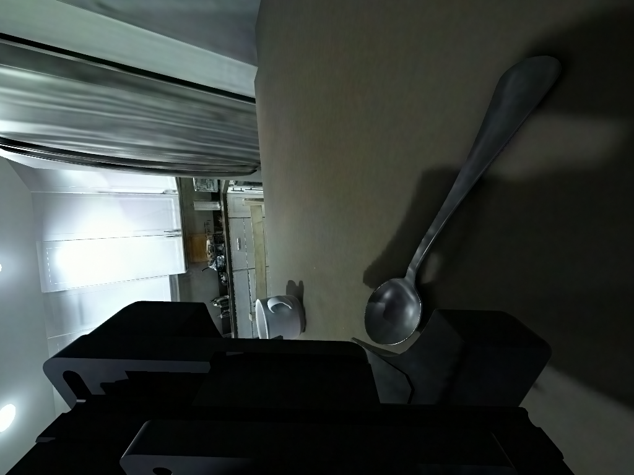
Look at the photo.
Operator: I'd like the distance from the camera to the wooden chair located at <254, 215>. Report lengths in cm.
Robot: Estimated at 74.3 cm.
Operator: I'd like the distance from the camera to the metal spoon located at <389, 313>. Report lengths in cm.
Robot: Estimated at 17.2 cm.
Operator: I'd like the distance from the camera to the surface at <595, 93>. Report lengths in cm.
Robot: Estimated at 7.9 cm.
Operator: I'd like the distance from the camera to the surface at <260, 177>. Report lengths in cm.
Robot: Estimated at 128.7 cm.
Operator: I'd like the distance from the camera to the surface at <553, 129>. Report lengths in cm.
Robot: Estimated at 8.9 cm.
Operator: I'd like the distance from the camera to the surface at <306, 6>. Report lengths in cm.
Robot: Estimated at 27.1 cm.
